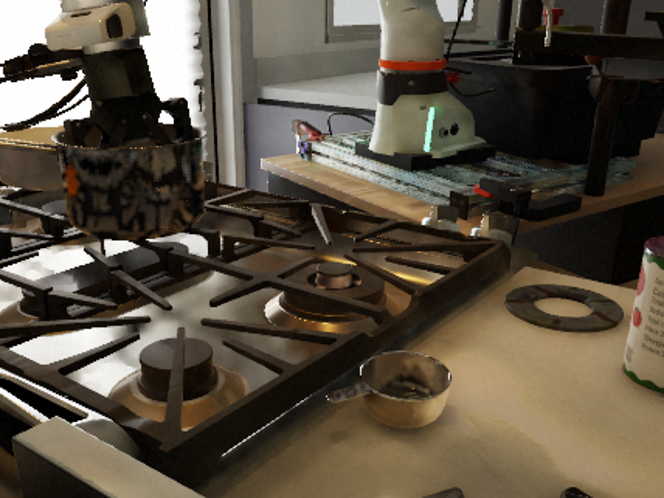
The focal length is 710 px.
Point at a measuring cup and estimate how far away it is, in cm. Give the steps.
Location: (427, 380)
Opposite edges: (359, 370), (444, 404)
Size in pixels = √((444 - 359)² + (404 - 370)²) = 92 px
Real size ≈ 6.8 cm
Depth = focal length · real size / size in pixels = 710 · 6.8 / 92 = 52.5 cm
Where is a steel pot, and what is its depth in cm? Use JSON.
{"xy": [101, 205], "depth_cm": 76.2}
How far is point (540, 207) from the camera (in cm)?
108.5
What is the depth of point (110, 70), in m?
0.76
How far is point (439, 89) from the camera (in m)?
1.25
